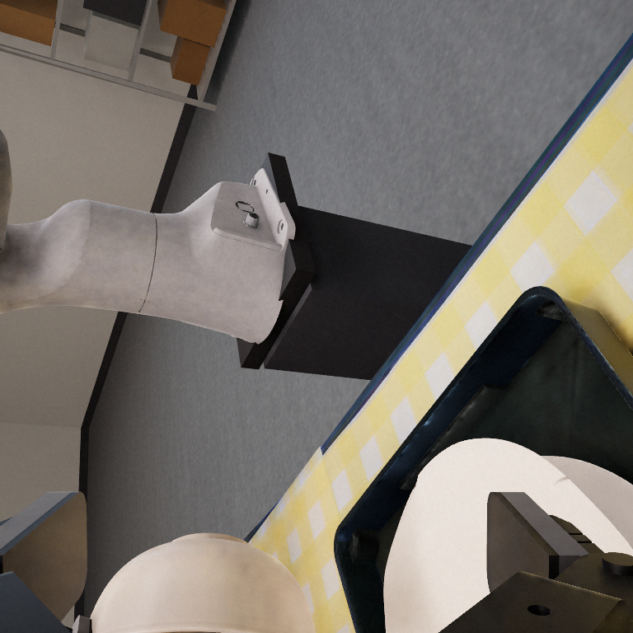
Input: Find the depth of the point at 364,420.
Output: ~55.9 centimetres
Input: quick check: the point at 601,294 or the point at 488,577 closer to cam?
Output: the point at 488,577
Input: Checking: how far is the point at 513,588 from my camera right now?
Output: ~7.8 centimetres
